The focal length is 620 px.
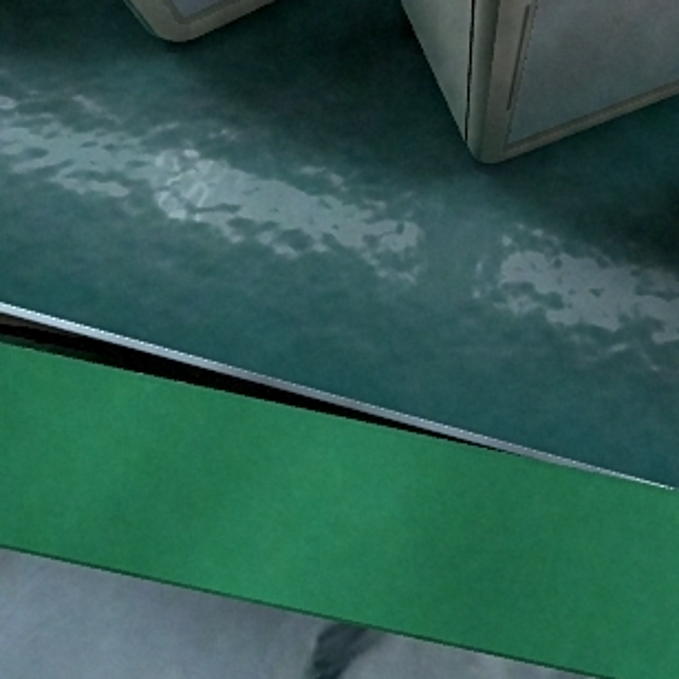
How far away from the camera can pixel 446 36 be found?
0.112m

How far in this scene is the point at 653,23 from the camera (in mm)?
98

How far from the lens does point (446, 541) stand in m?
0.073

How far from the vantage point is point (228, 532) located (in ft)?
0.252

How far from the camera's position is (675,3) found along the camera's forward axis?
92mm

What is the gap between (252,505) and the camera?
3.02 inches

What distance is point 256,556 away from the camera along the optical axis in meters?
0.076

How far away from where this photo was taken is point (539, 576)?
7.0 centimetres
